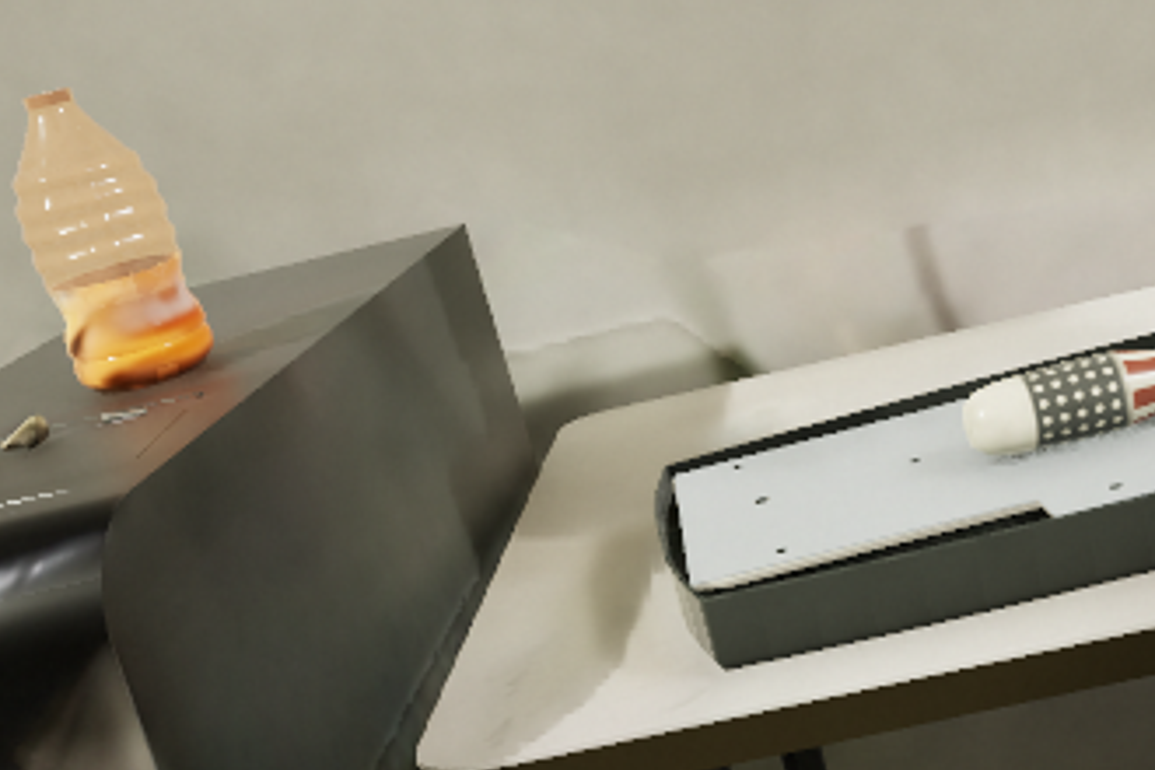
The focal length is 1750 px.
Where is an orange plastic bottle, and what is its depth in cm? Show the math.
Position in the image: (131, 260)
Edges: (49, 91), (152, 384)
Size in the image = √((152 − 49)² + (384 − 91)²) = 311 px
True size ≈ 10.8 cm
Distance from the camera = focal length × true size ÷ size in the image = 1750 × 10.8 ÷ 311 = 60.8 cm
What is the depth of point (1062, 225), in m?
0.938
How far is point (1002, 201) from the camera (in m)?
0.932
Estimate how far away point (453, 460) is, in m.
0.784
